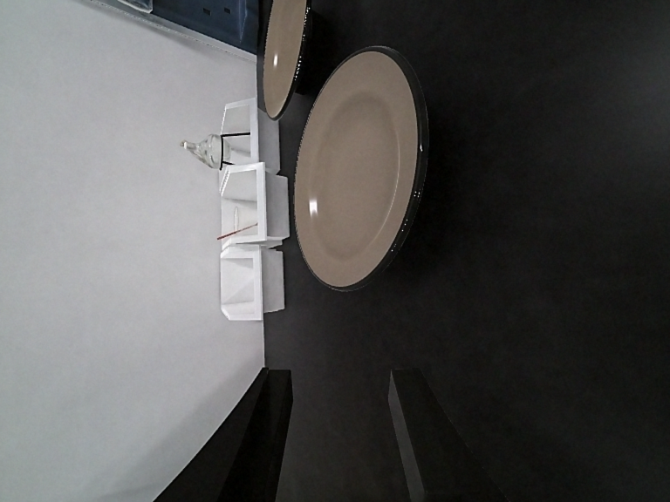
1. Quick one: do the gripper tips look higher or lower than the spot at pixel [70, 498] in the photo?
Higher.
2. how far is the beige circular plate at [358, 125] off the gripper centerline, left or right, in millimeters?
23 mm to the right.
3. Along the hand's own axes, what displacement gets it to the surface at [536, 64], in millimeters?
120 mm to the right, then 156 mm up, then 90 mm forward.
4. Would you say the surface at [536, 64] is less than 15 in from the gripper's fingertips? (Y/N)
Y.
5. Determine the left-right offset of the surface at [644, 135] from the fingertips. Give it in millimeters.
141 mm to the right.
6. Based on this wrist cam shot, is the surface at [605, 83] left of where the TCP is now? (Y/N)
N.
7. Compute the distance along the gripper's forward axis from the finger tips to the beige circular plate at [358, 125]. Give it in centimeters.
~19.6 cm.
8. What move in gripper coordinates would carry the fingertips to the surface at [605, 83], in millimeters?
135 mm to the right, then 137 mm up, then 58 mm forward.
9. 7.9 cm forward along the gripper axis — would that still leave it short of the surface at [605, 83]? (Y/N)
N.
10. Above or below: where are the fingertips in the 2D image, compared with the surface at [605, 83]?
Below.
